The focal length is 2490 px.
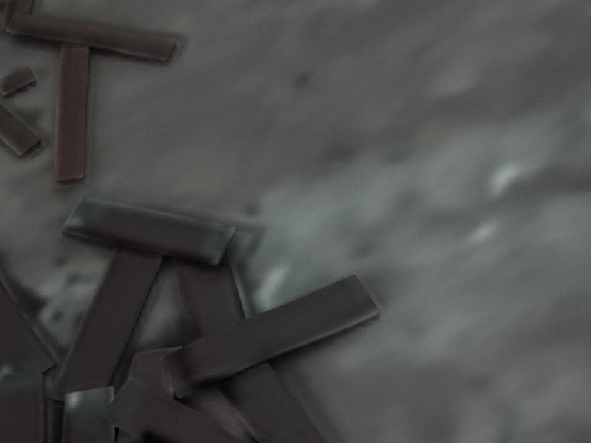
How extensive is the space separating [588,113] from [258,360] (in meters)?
0.14

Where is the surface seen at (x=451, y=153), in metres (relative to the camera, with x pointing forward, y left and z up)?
(0.851, -0.053, 0.023)

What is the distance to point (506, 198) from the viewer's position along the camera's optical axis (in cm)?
83.4

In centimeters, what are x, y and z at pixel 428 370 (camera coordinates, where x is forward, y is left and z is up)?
(79.9, -4.3, -4.8)

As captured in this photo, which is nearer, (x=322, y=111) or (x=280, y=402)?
(x=280, y=402)

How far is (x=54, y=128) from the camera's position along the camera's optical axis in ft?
2.95

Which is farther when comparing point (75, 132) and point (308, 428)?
point (75, 132)

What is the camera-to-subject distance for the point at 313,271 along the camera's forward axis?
2.733 ft

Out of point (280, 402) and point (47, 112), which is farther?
point (47, 112)

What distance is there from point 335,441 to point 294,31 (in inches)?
6.99

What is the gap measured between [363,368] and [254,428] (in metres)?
0.04

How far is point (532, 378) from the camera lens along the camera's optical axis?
31.04 inches

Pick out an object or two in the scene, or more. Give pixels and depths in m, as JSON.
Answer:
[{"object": "dark brown strip", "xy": [305, 325], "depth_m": 0.814}]

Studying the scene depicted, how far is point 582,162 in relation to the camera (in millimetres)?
836

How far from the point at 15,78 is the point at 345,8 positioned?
0.405ft

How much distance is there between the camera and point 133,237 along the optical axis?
0.85m

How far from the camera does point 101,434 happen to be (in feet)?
2.64

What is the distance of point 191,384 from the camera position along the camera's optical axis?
0.80 m
